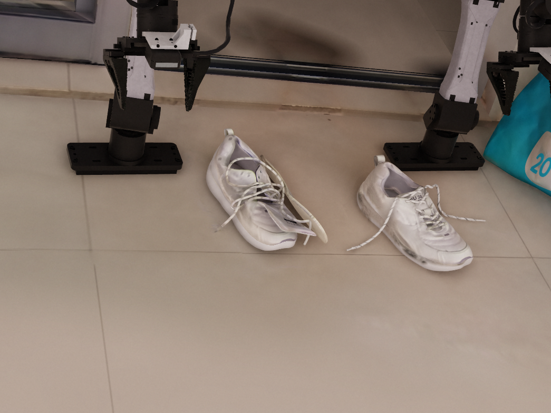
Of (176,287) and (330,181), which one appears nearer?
(176,287)

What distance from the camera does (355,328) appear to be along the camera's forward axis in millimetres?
1733

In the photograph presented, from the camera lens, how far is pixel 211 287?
1.739 metres

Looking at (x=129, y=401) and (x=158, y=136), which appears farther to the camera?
(x=158, y=136)

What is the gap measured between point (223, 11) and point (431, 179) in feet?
2.162

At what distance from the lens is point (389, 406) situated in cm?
161.4

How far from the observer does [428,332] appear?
1.762 m

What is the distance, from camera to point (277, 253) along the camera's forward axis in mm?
1841

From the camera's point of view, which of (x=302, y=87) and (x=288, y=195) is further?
(x=302, y=87)

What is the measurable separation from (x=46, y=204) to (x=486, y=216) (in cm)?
81.6

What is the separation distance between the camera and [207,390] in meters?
1.565

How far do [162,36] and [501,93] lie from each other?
59.6cm

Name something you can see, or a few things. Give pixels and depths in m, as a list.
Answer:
- white sneaker (381, 189): 1.938 m

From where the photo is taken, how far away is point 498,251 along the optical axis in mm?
1975

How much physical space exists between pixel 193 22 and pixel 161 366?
1016mm

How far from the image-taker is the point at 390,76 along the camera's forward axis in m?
2.374

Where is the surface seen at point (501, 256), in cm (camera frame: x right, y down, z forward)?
(40.8, 9.1, 196.3)

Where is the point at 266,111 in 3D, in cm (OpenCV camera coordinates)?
(-1.8, -19.1, 218.4)
